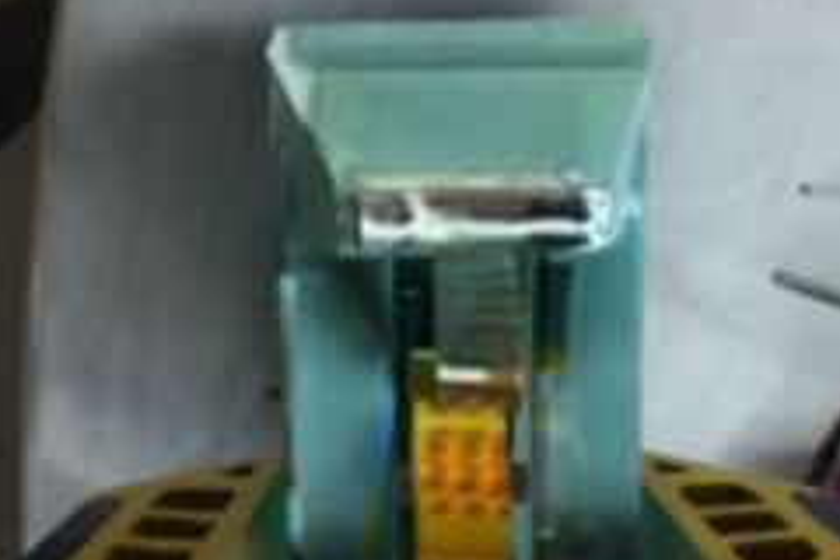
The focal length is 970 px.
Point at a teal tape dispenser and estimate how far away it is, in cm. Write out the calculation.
Position in the image: (495, 418)
Endpoints: (280, 355), (643, 348)
Size in pixels = √((643 - 280)² + (355 - 348)²) = 363 px
Physical size ≈ 4.9 cm
Depth = focal length · physical size / size in pixels = 970 · 4.9 / 363 = 13.1 cm
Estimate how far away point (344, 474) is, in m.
0.13
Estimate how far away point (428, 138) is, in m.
0.11
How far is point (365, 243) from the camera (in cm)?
10.9
